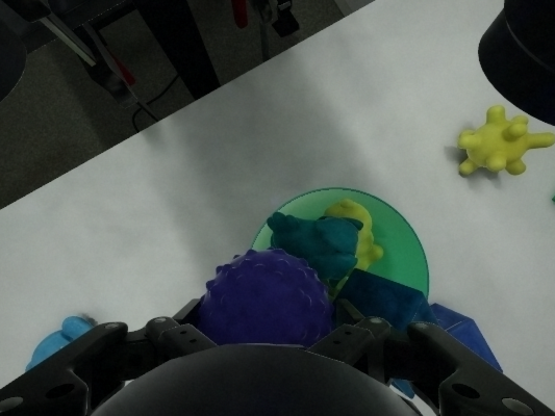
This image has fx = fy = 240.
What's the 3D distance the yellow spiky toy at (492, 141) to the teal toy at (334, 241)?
about 212 mm
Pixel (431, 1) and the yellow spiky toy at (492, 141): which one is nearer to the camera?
the yellow spiky toy at (492, 141)
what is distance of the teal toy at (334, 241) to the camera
about 169 mm
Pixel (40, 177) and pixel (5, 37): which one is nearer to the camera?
pixel (5, 37)
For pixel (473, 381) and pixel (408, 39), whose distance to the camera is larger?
pixel (408, 39)
